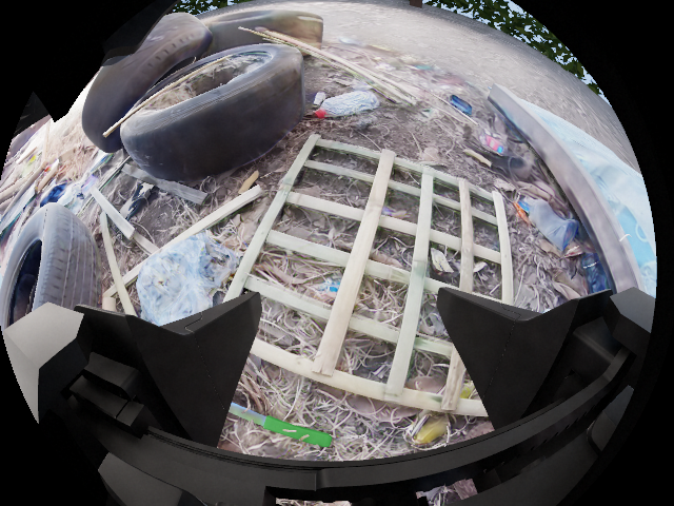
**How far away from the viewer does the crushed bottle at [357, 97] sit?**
641 mm.

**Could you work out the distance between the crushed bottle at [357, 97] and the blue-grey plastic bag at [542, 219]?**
651 mm.

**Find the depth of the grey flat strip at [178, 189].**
499 mm.

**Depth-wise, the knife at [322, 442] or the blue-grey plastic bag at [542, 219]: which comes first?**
The knife.

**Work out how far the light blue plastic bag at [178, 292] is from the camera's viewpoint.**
385 mm.

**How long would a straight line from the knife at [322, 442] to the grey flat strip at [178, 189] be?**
629 mm.

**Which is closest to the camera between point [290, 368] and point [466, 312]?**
Point [466, 312].

